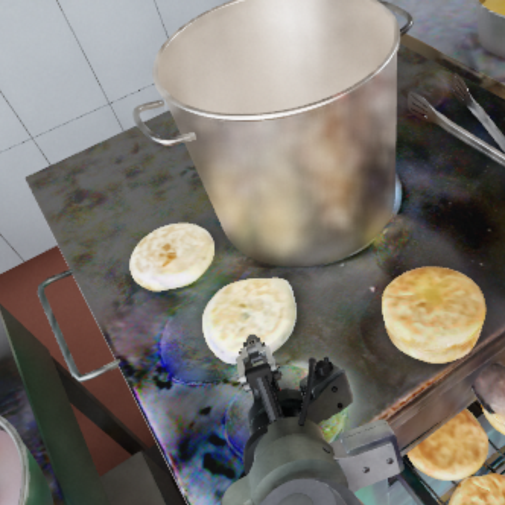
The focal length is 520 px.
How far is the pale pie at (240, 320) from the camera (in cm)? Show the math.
Real size: about 12.0 cm
Endpoints: (203, 331), (296, 305)
Size in pixels = sqrt((296 - 203)^2 + (331 - 305)^2) = 97 px
Distance from the camera = focal length * real size / size in pixels = 520 * 12.0 / 97 = 64.3 cm
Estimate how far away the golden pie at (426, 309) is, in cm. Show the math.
Real size: about 11.7 cm
Endpoints: (381, 309), (484, 309)
Size in pixels = 484 - 381 = 103 px
Distance from the camera = focal length * real size / size in pixels = 520 * 11.7 / 103 = 59.1 cm
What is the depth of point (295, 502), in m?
0.330
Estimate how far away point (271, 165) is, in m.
0.576
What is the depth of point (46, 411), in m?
0.876
